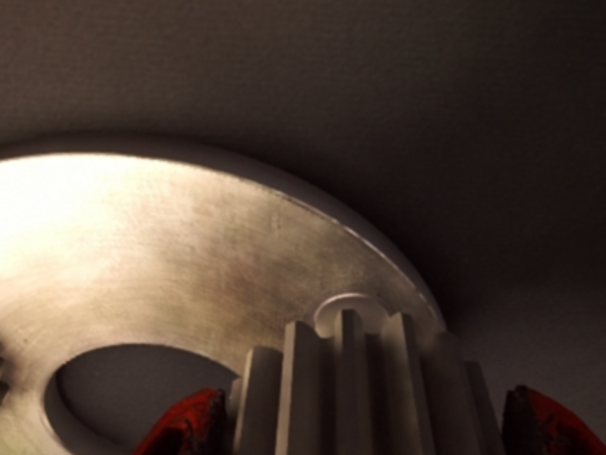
(1) Tell me how far it is between the point at column 143, row 408 and the point at column 207, row 113. Answer in inches. Tell me briefly.
Solution: Approximately 3.2 in.
(2) which is deeper the point at column 143, row 408 or the point at column 250, row 261
Tell me briefly.
Solution: The point at column 143, row 408.
(3) Does the point at column 327, row 90 appear closer to the camera than the point at column 44, row 391 in this picture?
Solution: yes
